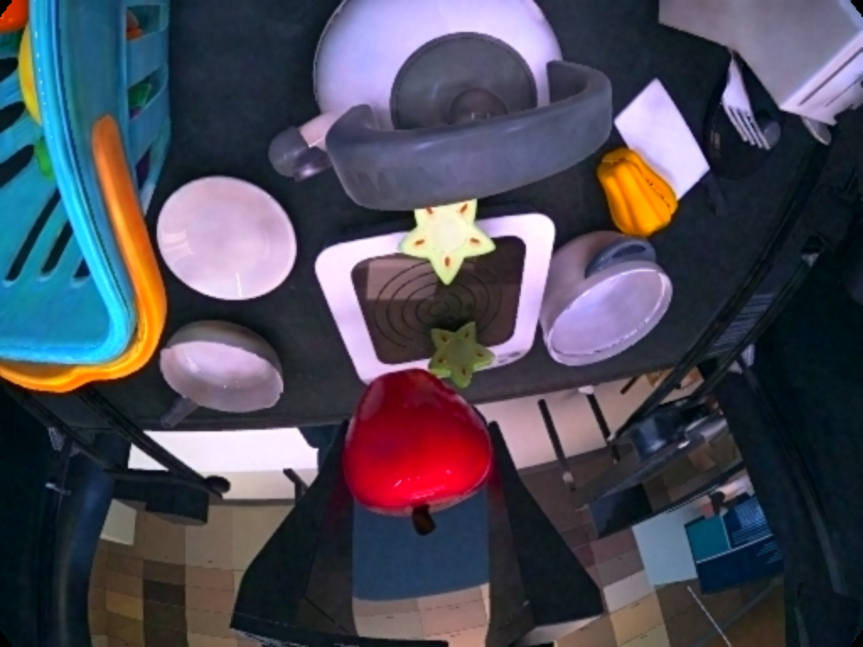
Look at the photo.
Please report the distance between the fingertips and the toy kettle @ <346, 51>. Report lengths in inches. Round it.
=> 6 in
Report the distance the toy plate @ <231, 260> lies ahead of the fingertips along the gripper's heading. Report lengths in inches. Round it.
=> 5 in
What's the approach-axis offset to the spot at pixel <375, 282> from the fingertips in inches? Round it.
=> 4 in
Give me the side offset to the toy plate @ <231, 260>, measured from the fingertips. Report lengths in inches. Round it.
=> left: 5 in
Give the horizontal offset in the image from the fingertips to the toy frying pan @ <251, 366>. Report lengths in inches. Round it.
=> left: 7 in
